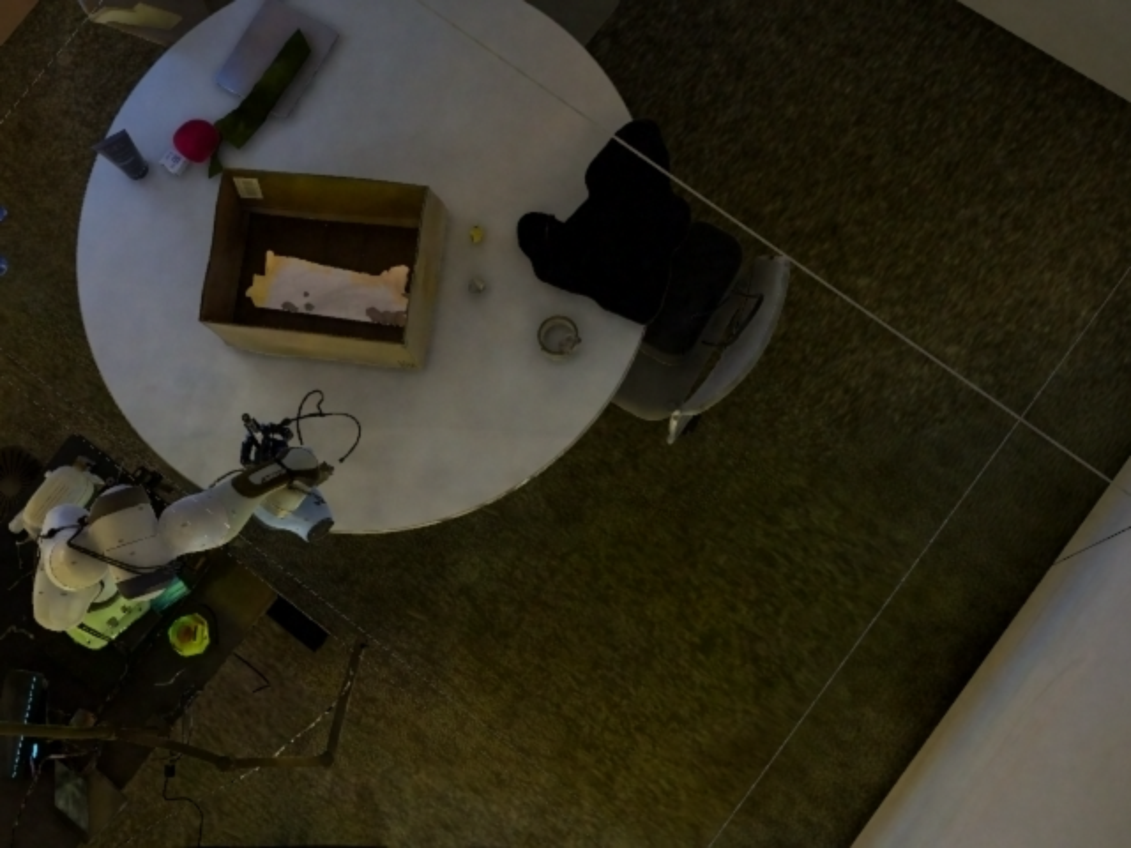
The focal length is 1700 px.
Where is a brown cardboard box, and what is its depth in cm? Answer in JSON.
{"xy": [368, 234], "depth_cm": 395.8}
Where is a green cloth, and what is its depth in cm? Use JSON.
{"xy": [273, 80], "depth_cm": 402.1}
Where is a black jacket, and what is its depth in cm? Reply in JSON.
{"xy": [628, 205], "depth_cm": 382.1}
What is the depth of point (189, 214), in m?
4.011
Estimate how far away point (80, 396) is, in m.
4.701
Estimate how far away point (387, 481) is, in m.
3.860
